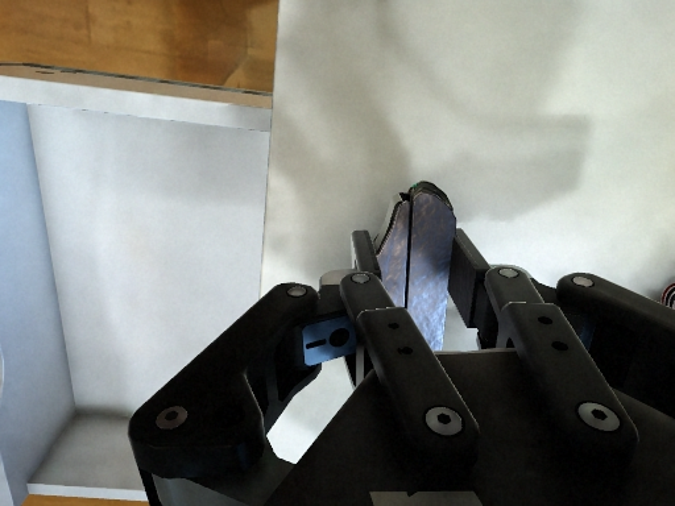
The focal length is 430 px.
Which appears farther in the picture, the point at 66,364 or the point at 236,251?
the point at 66,364

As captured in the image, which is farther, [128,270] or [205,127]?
[128,270]

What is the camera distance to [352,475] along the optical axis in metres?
0.069

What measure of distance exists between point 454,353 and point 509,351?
1.3cm

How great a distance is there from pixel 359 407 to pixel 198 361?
1.40 inches

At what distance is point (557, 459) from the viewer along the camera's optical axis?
0.070m

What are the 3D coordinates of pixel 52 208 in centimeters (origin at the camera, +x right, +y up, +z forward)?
(-21.8, 3.4, 32.7)

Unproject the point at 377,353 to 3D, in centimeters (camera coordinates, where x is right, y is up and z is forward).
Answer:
(0.8, -2.0, 8.7)

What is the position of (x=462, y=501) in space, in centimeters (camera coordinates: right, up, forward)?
(1.9, -3.7, 6.4)

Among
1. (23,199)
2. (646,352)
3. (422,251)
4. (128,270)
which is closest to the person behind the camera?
(646,352)

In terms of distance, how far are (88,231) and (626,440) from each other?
0.362 meters

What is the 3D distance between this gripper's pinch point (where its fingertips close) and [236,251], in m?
0.205

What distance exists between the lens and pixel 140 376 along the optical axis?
0.392m

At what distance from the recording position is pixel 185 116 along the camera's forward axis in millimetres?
231

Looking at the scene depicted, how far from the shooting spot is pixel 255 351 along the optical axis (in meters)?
0.095

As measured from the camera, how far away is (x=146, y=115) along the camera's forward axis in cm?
23.0

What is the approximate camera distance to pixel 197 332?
374mm

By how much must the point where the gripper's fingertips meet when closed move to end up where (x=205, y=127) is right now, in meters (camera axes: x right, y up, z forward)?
(-0.121, 0.089, 0.136)

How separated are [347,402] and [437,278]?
86 mm

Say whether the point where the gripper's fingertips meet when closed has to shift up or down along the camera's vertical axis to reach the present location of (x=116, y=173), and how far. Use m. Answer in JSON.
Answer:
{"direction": "up", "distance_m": 0.059}

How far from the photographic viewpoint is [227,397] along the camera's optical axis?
0.267 feet

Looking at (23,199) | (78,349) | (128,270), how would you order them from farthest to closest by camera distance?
(78,349) → (128,270) → (23,199)

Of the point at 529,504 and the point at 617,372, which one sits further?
the point at 617,372

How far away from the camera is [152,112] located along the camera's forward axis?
0.230 m

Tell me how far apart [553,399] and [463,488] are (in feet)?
0.075

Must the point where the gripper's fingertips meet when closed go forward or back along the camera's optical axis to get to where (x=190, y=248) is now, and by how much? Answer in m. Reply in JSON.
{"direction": "forward", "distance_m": 0.173}
